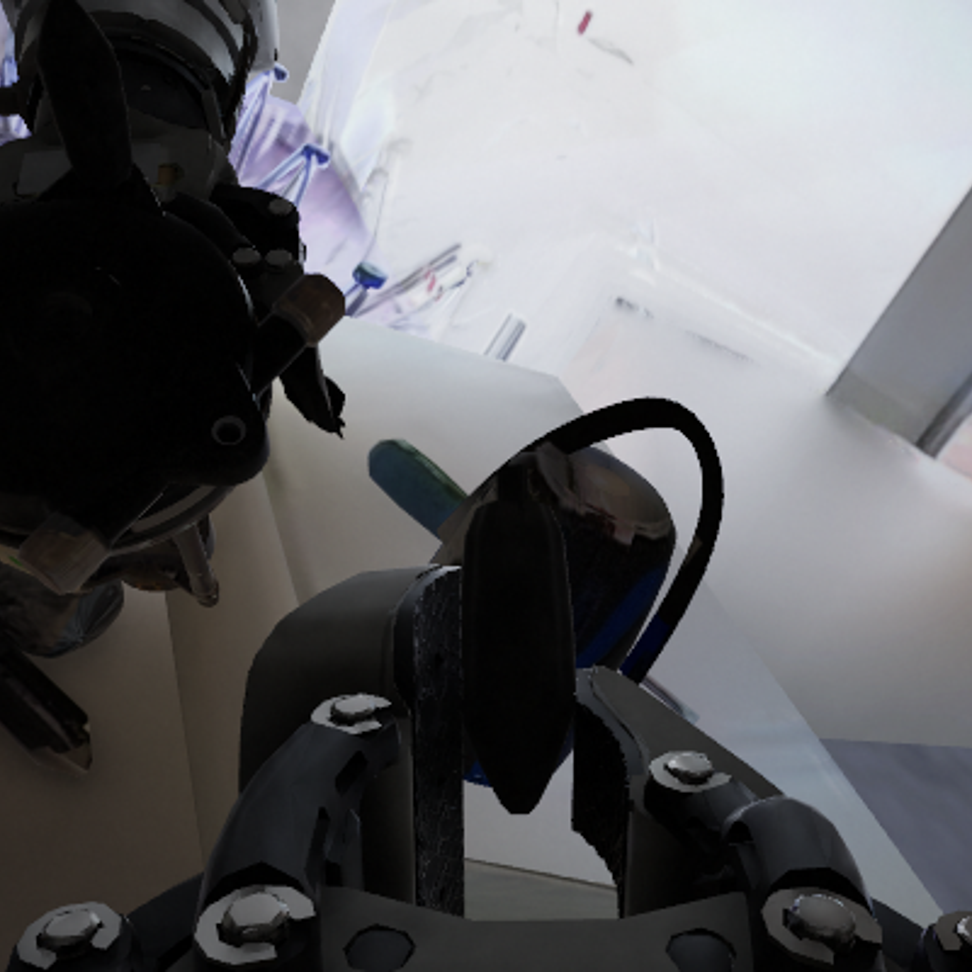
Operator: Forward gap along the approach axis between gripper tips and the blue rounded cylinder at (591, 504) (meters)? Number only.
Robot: 0.203
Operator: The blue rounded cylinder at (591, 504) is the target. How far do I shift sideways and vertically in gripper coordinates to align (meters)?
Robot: 0.030 right; 0.022 down
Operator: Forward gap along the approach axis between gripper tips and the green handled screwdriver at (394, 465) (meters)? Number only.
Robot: 0.370
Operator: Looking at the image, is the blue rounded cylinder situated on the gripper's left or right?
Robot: right
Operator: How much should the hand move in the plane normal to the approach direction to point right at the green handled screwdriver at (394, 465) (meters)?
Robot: 0.060 left; 0.046 down
